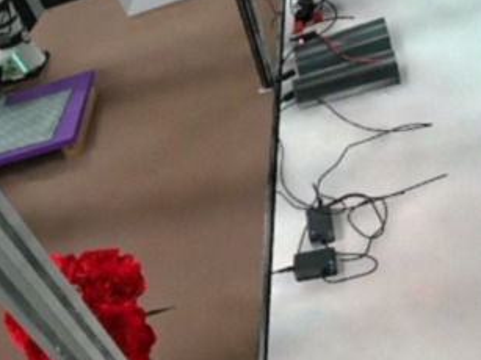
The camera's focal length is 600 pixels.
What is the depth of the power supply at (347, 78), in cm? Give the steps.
Actual size: about 26.7 cm
Edges: (294, 93), (397, 66)
Size in pixels = sqrt((397 - 294)^2 + (93 - 66)^2) = 106 px
Depth = focal length * actual size / size in pixels = 600 * 26.7 / 106 = 151.1 cm
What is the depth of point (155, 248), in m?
1.387
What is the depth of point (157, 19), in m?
2.336
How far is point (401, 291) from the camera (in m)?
1.089
